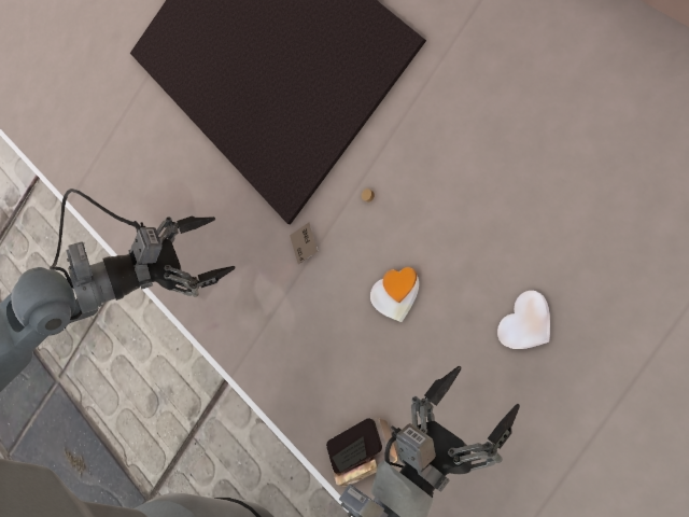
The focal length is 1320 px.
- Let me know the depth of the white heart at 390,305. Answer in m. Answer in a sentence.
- The white heart at 390,305 lies at roughly 2.03 m from the camera.
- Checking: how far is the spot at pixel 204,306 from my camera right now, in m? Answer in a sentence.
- The z-distance from the camera to the spot at pixel 204,306 is 2.29 m.
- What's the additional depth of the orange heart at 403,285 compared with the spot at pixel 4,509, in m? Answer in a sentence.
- Along the optical axis, the orange heart at 403,285 is offset behind the spot at pixel 4,509 by 0.37 m.
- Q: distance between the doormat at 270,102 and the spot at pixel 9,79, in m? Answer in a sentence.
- The distance of the doormat at 270,102 from the spot at pixel 9,79 is about 0.79 m.
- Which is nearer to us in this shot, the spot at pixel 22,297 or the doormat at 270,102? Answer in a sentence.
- In the depth comparison of the spot at pixel 22,297 and the doormat at 270,102, the closer one is the spot at pixel 22,297.
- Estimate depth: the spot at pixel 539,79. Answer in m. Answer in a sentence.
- From the lens, the spot at pixel 539,79 is about 1.98 m away.
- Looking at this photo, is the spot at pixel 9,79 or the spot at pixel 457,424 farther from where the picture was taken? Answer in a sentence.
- Of the spot at pixel 9,79 and the spot at pixel 457,424, the more distant from the viewpoint is the spot at pixel 9,79.
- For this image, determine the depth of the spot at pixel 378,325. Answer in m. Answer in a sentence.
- The spot at pixel 378,325 sits 2.05 m from the camera.
